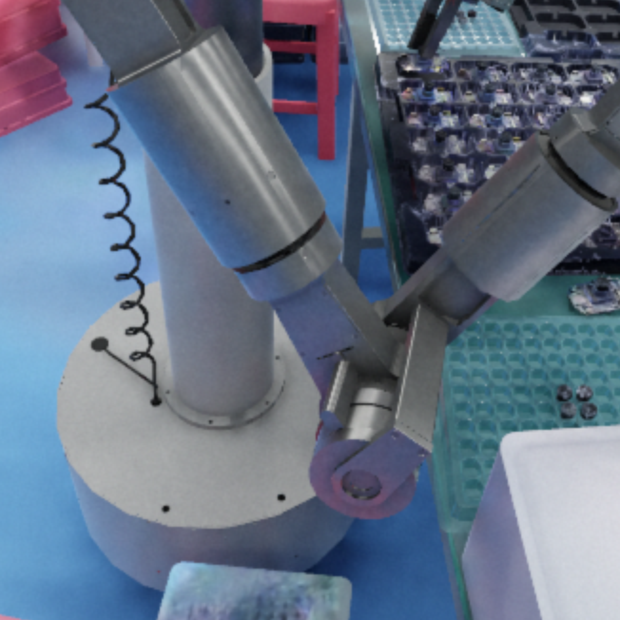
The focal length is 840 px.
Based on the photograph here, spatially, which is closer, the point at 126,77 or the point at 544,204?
the point at 126,77

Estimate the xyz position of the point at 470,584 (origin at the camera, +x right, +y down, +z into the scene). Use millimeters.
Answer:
(119, 198, 634)

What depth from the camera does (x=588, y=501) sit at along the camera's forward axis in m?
0.53

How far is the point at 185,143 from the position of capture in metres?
0.45

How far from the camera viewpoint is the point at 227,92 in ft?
1.47

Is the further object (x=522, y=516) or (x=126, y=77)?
(x=522, y=516)

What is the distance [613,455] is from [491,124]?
0.57m

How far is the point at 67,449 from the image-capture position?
1.33m

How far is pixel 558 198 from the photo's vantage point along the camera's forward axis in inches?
19.13

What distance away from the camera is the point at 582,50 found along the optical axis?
3.728 feet

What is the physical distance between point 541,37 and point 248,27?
49.1cm

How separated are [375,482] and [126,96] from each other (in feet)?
0.86

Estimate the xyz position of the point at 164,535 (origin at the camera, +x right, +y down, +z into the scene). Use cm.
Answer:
(-19.9, 31.1, 127.2)

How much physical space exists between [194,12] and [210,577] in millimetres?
609

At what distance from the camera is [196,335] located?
3.976 ft

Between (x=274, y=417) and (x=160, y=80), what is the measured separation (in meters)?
0.97

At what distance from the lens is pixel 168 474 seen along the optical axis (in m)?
1.30

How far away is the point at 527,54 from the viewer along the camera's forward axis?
1154 mm

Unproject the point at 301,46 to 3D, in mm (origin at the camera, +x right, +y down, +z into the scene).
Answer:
(-28, -750, 2339)

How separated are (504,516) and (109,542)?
974mm
